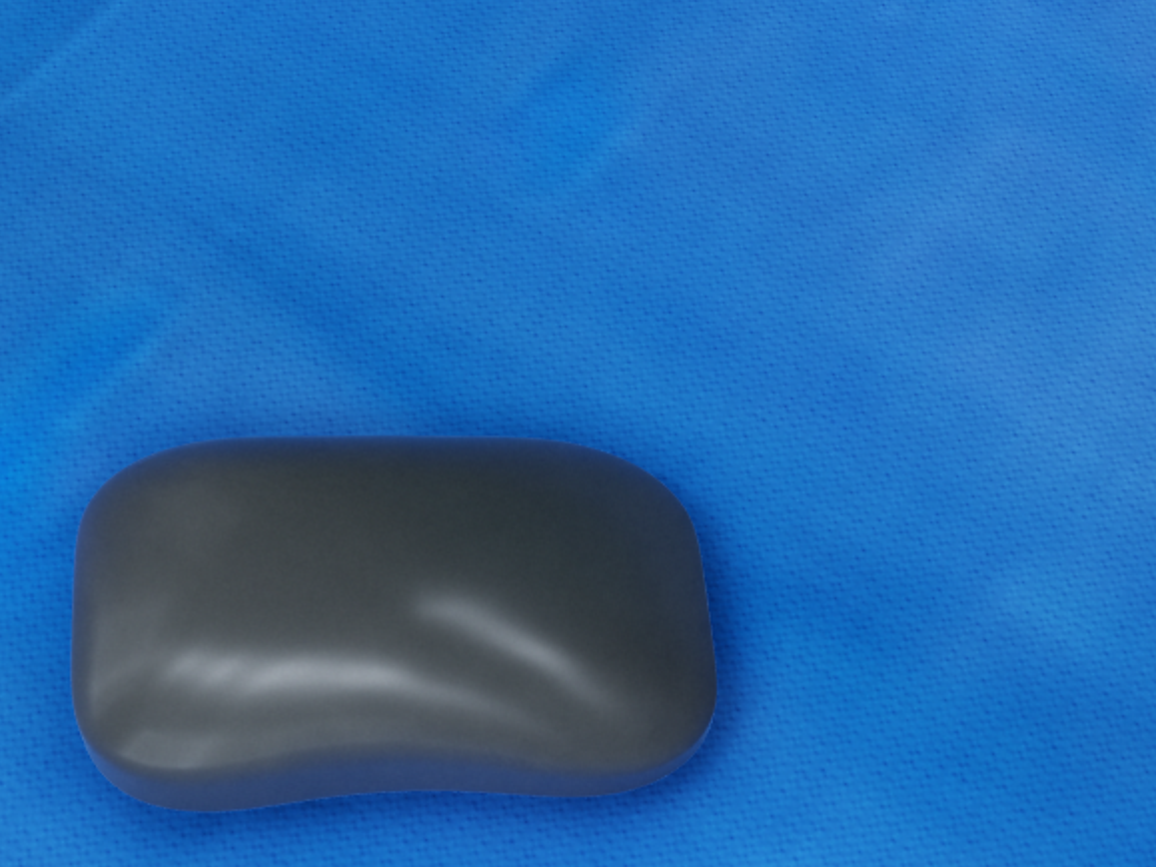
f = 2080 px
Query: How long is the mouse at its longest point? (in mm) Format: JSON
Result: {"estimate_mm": 103}
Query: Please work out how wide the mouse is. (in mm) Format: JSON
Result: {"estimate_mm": 58}
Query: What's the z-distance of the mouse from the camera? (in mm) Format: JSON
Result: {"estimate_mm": 318}
